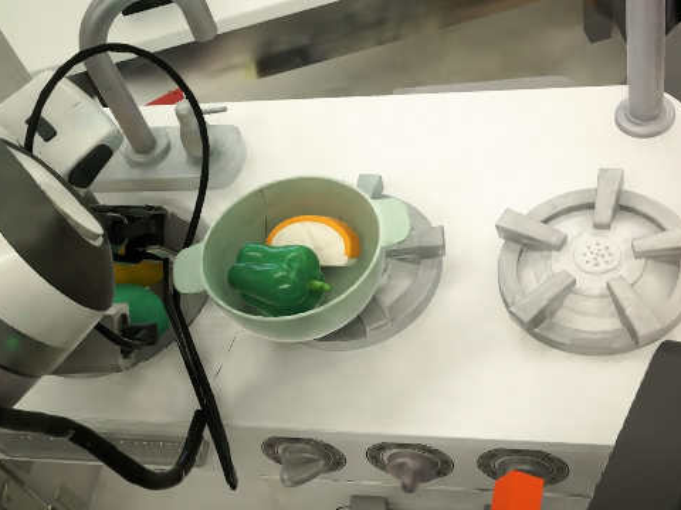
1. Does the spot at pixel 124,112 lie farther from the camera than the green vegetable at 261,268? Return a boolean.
true
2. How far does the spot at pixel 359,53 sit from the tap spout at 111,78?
around 149.5 centimetres
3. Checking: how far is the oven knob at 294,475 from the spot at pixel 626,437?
around 36.7 centimetres
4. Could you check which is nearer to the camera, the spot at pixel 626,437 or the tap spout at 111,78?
the spot at pixel 626,437
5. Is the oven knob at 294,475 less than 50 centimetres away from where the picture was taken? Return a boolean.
false
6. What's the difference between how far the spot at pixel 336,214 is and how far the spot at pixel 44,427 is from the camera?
around 17.7 centimetres
